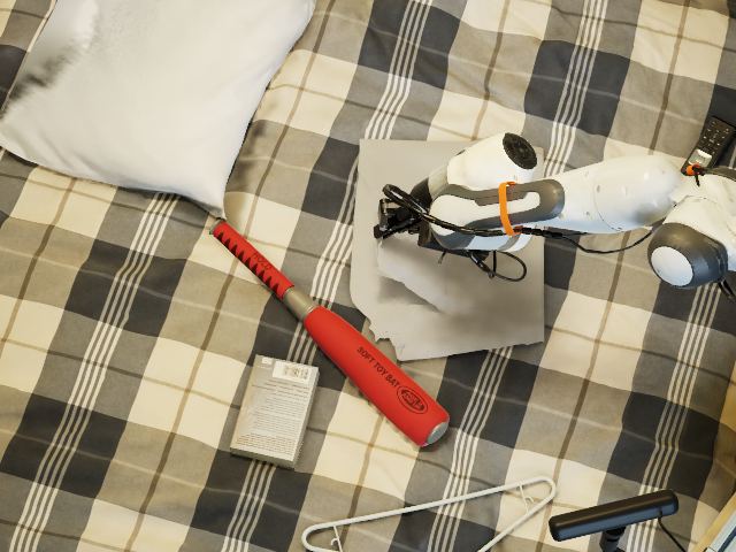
> how far away is point column 194, row 37 from the camera in this shot
Round it.
Roughly 4.6 metres.
> I'd like the distance from the camera to the small rectangular box at pixel column 290, row 391. Round it.
Roughly 4.4 metres.
> Along the viewing direction, how far away is point column 428, row 121? Round it.
Roughly 4.7 metres.
> Depth of point column 366, row 315 from the viewer? Round it.
Roughly 4.5 metres.
> From this vantage point, how far off is the red bat at pixel column 421, row 422? Round it.
Roughly 4.4 metres.
> Taking 6 metres as the threshold, is point column 10, row 420 beyond it from the camera? Yes or no?
No.
> Could you estimate how far point column 434, row 531 is from the camera? Round it.
Roughly 4.3 metres.
> For this image, determine the depth of point column 197, row 346. Round it.
Roughly 4.5 metres.
